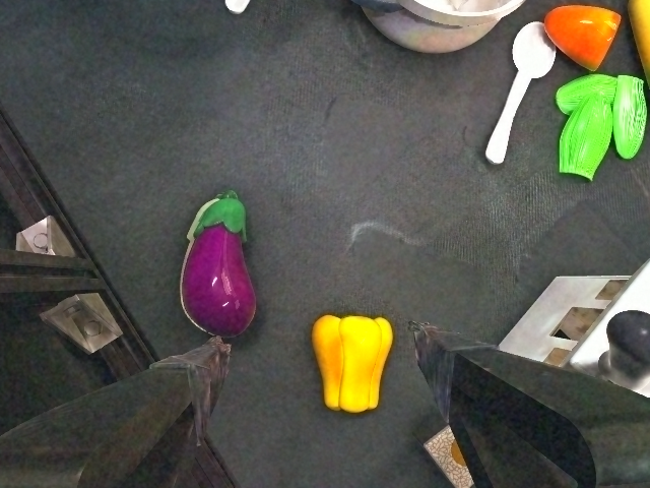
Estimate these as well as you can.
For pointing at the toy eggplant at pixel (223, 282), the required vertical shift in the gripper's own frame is down.
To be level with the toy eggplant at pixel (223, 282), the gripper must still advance 8.8 cm.
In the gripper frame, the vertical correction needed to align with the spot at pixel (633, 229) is 2.7 cm down.
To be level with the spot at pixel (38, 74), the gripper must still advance 17.3 cm.
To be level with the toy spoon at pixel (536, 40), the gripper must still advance 21.0 cm.
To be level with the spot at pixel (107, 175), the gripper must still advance 14.6 cm.
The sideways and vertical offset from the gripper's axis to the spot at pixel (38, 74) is 16.3 cm left and 7.3 cm up.
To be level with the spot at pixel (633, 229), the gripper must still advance 15.2 cm.
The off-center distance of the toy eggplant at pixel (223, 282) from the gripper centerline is 4.7 cm left.
